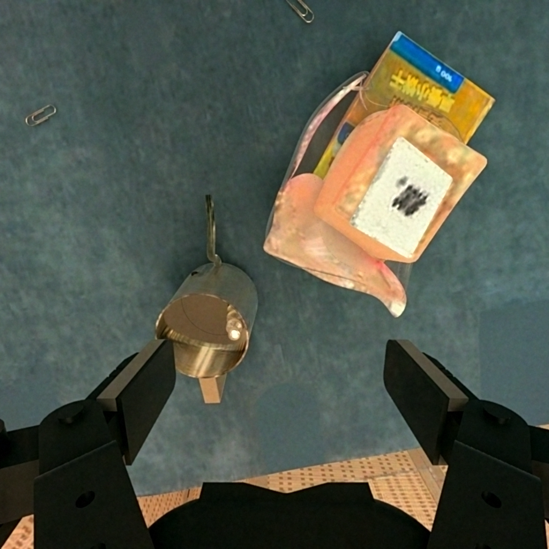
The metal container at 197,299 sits 167 millimetres from the gripper's fingertips.
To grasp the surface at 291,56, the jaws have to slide right.
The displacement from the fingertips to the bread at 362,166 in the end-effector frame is 52 millimetres to the right, 85 millimetres up and 73 millimetres forward.
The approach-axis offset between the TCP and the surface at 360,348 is 151 millimetres.
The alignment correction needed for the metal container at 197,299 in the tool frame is 77 millimetres to the left and 25 millimetres down.
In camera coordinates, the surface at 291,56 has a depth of 218 millimetres.
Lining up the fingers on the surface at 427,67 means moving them 104 millimetres to the right and 155 millimetres up.
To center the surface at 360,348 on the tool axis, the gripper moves 86 millimetres to the right and 80 millimetres down.
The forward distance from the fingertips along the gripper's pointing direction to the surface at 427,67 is 113 millimetres.
